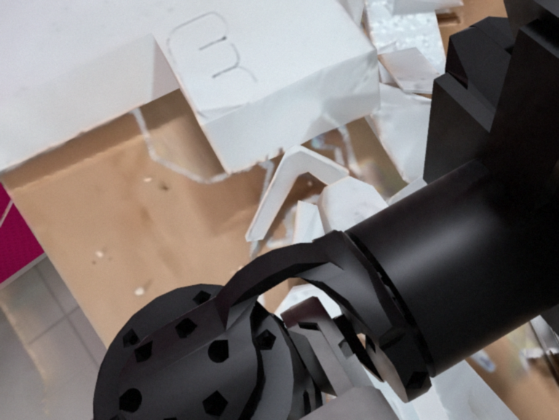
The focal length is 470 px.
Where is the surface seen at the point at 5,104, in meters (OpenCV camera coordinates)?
(-0.163, -0.063, 0.280)

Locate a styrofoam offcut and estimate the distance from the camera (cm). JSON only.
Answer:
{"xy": [399, 62], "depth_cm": 32.0}

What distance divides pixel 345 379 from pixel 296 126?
181mm

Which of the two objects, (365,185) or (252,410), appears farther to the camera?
(365,185)

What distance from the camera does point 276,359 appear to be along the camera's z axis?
0.445 feet

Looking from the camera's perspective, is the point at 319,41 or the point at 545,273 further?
the point at 319,41

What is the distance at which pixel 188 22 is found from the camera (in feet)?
0.913

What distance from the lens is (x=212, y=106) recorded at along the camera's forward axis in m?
0.254

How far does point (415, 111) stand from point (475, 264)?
165mm

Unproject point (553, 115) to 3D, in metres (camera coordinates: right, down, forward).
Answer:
(0.058, -0.020, 0.100)

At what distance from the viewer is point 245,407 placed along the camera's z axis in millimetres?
124

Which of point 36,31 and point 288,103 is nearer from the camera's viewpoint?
point 288,103

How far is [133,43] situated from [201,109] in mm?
69

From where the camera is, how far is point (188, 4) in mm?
284

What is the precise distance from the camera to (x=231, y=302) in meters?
0.132

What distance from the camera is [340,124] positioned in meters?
0.292

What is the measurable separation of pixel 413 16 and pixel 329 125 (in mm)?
120

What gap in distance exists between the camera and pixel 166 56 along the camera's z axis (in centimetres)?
27.1
